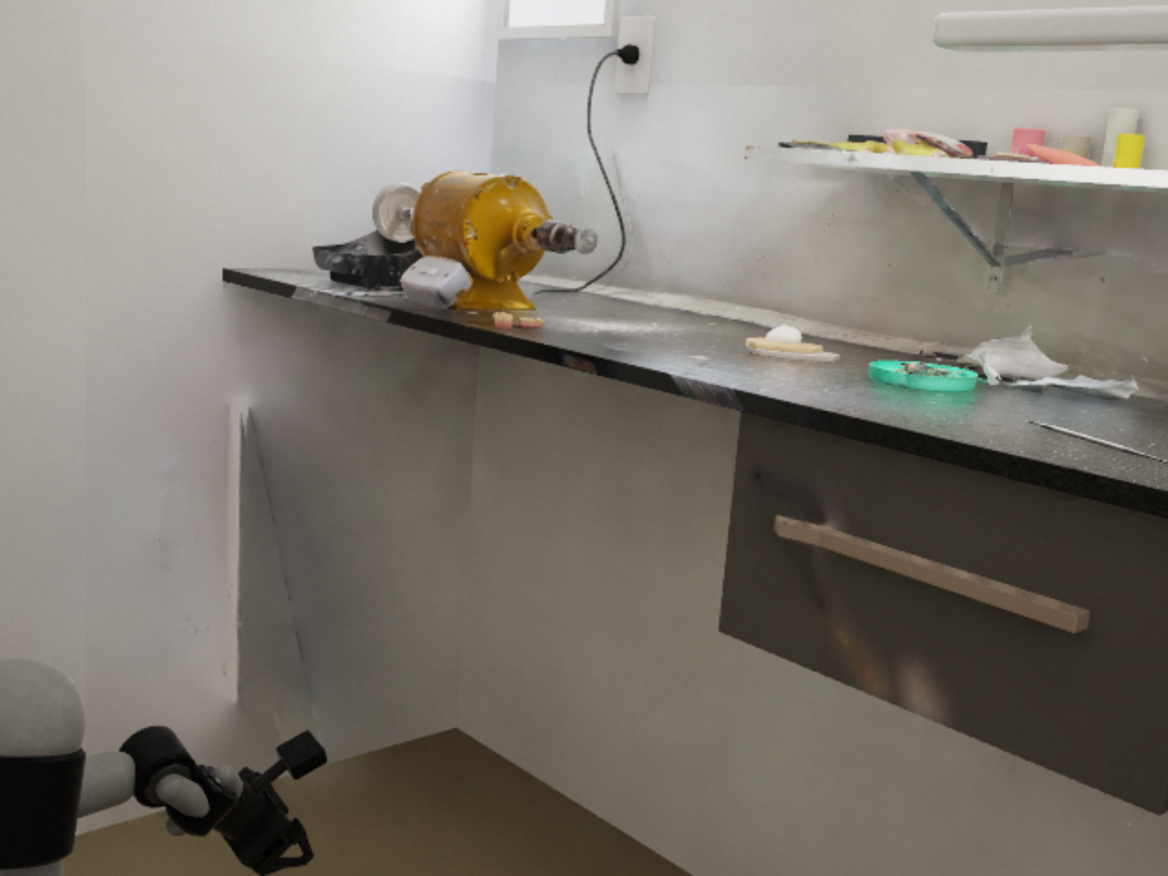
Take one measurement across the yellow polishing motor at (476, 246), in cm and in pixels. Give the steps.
Actual size ≈ 18.0 cm
Edge pixels: (467, 310), (488, 173)
Size in pixels = √((488 - 467)² + (310 - 173)²) = 139 px
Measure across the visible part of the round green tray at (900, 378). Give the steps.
Actual size ≈ 11.0 cm
Edge pixels: (868, 369), (975, 383)
Size in pixels = √((975 - 868)² + (383 - 369)²) = 108 px
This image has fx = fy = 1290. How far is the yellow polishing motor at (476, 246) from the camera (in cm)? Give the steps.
Distance from the camera = focal length · actual size / size in pixels = 1290 · 18.0 / 139 = 167.1 cm
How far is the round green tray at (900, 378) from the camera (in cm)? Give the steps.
Distance from the camera = focal length · actual size / size in pixels = 1290 · 11.0 / 108 = 131.4 cm
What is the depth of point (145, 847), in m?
1.99
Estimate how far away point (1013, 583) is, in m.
1.06
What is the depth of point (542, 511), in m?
2.25
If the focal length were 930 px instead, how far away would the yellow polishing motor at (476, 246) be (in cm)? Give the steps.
Distance from the camera = focal length · actual size / size in pixels = 930 · 18.0 / 139 = 120.4 cm
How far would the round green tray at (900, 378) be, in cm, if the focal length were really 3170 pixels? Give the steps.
Distance from the camera = focal length · actual size / size in pixels = 3170 · 11.0 / 108 = 322.9 cm
